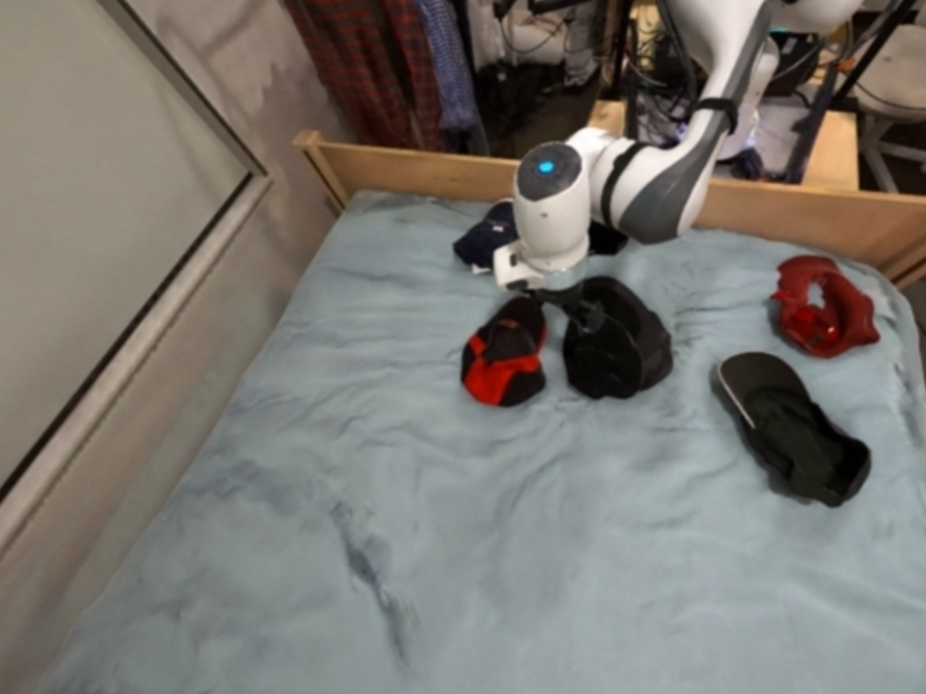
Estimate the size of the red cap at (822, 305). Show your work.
Physical span ~ 23.4 cm
Edges: (805, 255), (840, 354)
Apparent span = sqrt((840 - 805)**2 + (354 - 255)**2) = 105 px
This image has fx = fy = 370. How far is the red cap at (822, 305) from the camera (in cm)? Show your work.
Depth = focal length * physical span / apparent span = 370 * 23.4 / 105 = 82.5 cm
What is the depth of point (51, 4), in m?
0.867
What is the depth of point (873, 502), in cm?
62.9
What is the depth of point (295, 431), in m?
0.848
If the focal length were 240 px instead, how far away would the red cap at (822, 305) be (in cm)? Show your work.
Depth = focal length * physical span / apparent span = 240 * 23.4 / 105 = 53.5 cm
